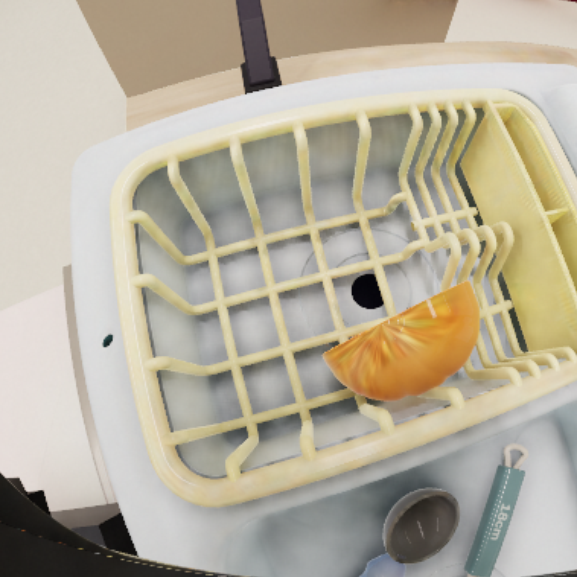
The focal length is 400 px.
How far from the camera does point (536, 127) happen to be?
144mm

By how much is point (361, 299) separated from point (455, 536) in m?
0.136

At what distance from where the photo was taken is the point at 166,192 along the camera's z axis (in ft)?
0.588

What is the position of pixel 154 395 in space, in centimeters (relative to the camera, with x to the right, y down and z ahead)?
(-4.5, 3.3, 12.6)

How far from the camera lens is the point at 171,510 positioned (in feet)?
0.397

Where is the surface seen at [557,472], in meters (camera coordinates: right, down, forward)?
(0.137, 0.098, 0.161)

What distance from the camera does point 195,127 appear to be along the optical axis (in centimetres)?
15.8

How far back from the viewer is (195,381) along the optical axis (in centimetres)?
16.9

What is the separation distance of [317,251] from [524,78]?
0.135 meters

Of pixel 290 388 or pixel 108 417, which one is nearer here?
pixel 108 417

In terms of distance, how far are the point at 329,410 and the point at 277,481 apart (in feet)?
0.219

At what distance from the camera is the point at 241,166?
15.1 cm

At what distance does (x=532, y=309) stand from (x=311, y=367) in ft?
0.334

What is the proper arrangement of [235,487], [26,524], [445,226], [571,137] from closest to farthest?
[26,524] → [235,487] → [571,137] → [445,226]

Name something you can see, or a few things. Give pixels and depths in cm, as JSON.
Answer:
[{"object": "yellow dish drainer", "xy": [556, 315], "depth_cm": 13.1}, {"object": "blue-handled utensil", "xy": [428, 513], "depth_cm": 16.2}]

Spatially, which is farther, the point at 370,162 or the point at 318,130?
the point at 370,162

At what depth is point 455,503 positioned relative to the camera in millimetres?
150

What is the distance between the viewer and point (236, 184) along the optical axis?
0.629 ft
